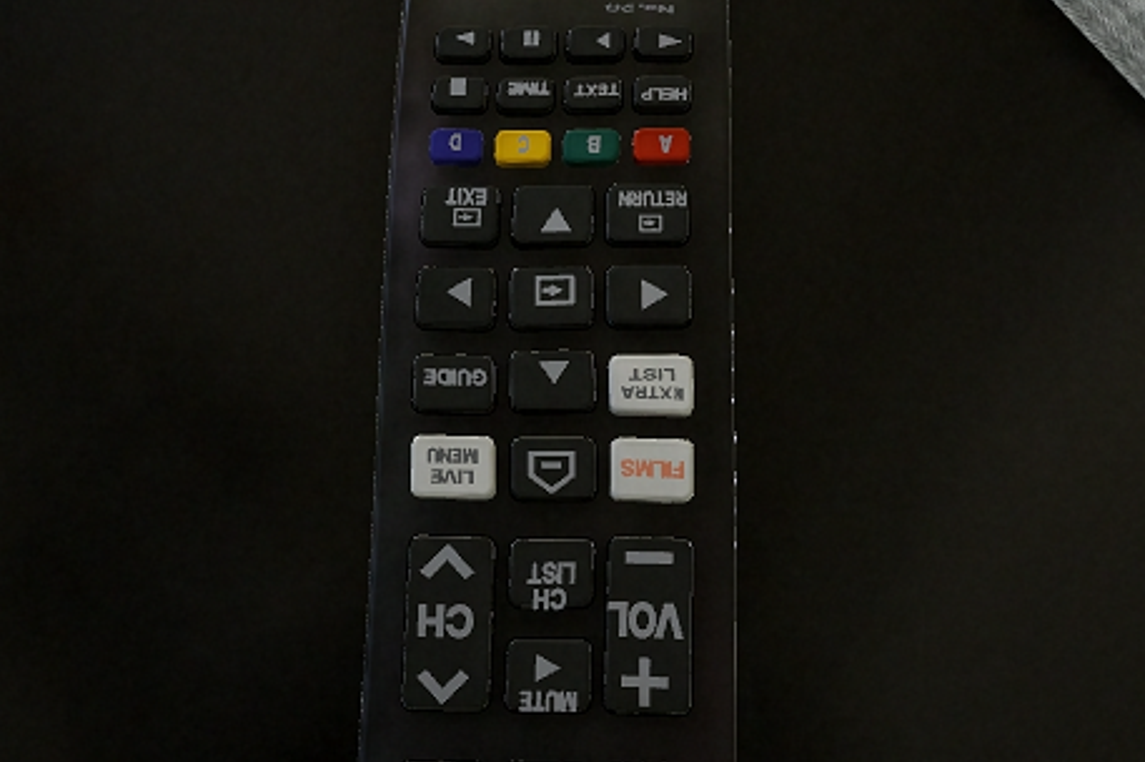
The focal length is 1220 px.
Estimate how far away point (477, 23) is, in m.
0.161
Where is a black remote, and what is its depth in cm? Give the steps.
Location: (595, 617)
Opposite edges: (378, 401), (734, 401)
Size in pixels = 734 − 378 = 356 px
Actual size ≈ 4.3 cm
Distance = focal length × actual size ÷ size in pixels = 1220 × 4.3 ÷ 356 = 14.7 cm
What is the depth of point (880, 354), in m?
0.207
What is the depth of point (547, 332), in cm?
14.9
